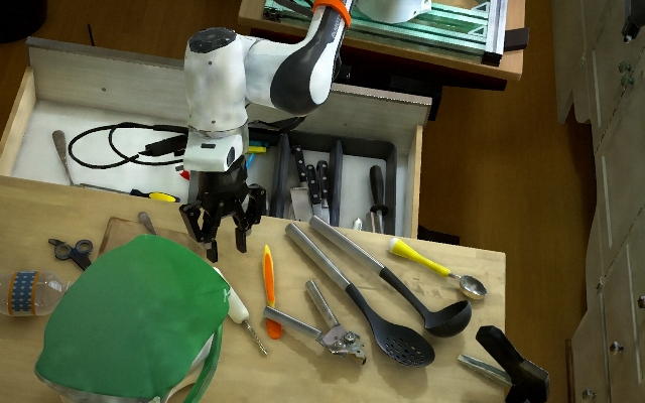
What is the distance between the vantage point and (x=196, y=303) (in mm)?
1616

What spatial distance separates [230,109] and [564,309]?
1634mm

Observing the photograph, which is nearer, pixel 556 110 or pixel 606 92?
pixel 606 92

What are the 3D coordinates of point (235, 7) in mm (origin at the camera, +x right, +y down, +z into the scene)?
(-268, -597, 3631)

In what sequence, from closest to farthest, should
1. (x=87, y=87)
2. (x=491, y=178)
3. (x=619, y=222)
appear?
(x=87, y=87) → (x=619, y=222) → (x=491, y=178)

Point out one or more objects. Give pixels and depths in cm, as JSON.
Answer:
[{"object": "knife", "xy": [316, 212], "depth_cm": 224.7}, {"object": "slotted kitchen utensil", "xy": [386, 328], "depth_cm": 189.7}, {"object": "white handled peeler", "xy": [236, 308], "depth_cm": 187.7}, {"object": "green topped container", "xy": [152, 294], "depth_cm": 161.7}, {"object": "ladle", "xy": [452, 315], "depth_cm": 192.3}]

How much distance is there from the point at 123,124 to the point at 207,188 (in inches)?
6.40

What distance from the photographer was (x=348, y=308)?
192.2 centimetres

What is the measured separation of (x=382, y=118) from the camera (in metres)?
2.321

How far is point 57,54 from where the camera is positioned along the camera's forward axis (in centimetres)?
227.1

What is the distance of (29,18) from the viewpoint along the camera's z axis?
3.400 metres

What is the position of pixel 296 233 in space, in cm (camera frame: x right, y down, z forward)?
(-4.3, 5.3, 197.6)

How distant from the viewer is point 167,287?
162.7 centimetres

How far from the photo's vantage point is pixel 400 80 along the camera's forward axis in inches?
124.13

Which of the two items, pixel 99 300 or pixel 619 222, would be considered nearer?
pixel 99 300

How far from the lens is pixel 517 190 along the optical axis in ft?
10.847

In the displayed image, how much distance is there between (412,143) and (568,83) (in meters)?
1.214

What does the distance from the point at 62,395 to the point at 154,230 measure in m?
0.438
